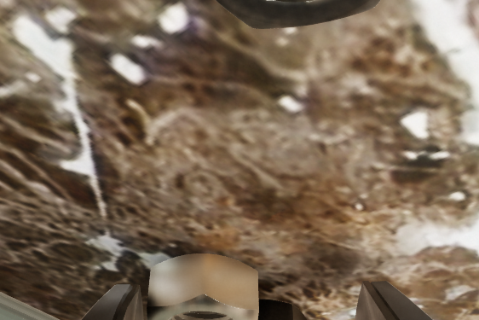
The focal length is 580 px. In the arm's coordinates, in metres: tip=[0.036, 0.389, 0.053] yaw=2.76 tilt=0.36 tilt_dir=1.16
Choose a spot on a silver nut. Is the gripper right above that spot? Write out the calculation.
Silver nut: pixel (195, 317)
Going straight down, the gripper lands at: (249, 269)
Offset right in the picture ≈ -0.011 m
Offset up in the picture ≈ -0.011 m
Picture right, in the arm's axes = (cos(yaw), sin(yaw)) = (cos(2.76), sin(2.76)) = (-0.928, 0.372)
Picture up, in the arm's axes = (-sin(yaw), cos(yaw)) = (-0.372, -0.928)
Move = offset right × picture right + offset up × picture up = -0.011 × (-0.928, 0.372) + (-0.011) × (-0.372, -0.928) = (0.014, 0.006) m
New position = tip + move = (0.036, 0.389) + (0.014, 0.006) = (0.050, 0.395) m
Length of the move = √(0.014² + 0.006²) = 0.015 m
Lined up (within 0.02 m)? 0.015 < 0.02, so yes
